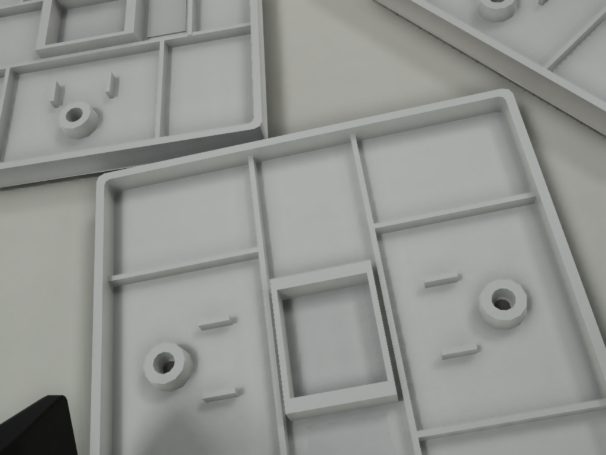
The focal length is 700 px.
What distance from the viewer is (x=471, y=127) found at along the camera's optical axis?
0.478 ft

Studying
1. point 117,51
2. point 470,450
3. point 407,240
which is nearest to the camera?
point 470,450

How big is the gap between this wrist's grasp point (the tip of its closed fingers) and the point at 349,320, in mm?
25

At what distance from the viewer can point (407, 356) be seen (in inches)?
4.91

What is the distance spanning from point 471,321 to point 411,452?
2.6 centimetres

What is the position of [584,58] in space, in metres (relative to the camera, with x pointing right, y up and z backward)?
(0.060, 0.036, -0.149)

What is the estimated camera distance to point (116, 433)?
127 millimetres

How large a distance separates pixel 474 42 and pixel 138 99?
78 mm

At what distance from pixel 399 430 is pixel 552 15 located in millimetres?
98

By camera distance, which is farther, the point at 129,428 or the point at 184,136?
the point at 184,136

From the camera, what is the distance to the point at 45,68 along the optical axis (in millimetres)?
175

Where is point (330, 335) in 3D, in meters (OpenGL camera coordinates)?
(0.005, -0.020, -0.129)

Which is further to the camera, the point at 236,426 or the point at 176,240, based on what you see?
the point at 176,240

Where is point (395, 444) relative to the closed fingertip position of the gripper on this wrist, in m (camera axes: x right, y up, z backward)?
(0.007, -0.006, -0.009)

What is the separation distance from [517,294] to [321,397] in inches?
1.52

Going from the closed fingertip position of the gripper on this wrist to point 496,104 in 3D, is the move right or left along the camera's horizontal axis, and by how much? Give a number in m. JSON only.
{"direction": "right", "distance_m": 0.031}

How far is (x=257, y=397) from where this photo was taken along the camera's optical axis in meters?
0.126

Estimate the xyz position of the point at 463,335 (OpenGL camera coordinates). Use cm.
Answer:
(2.9, -1.9, -12.5)

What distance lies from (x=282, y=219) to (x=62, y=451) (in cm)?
6.1

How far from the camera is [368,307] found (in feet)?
0.427

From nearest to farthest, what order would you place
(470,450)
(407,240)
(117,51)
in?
(470,450), (407,240), (117,51)

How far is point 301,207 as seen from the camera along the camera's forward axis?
0.471 feet

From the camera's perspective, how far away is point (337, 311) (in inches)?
5.15

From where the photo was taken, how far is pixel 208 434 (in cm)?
12.4

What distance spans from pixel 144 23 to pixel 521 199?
0.104 metres

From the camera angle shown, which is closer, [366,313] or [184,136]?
[366,313]
